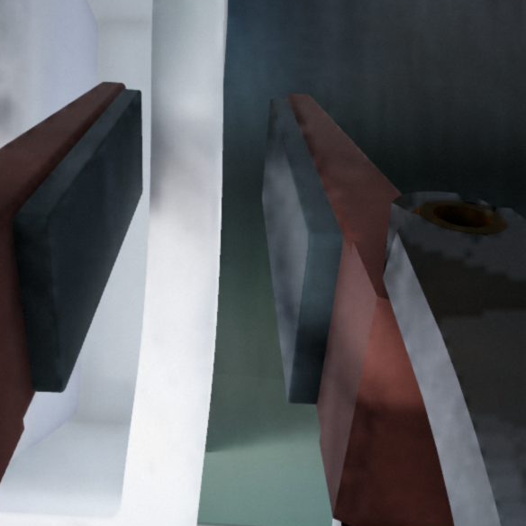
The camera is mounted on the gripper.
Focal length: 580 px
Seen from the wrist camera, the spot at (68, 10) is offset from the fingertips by 4.1 centimeters left.
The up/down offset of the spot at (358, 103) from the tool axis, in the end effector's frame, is 1.9 centimeters down.
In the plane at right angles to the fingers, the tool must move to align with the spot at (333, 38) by 4.6 centimeters right and 0.4 centimeters up.
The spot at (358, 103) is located 14.2 centimeters from the end effector's fingertips.
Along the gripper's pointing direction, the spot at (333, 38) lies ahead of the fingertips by 14.3 centimeters.
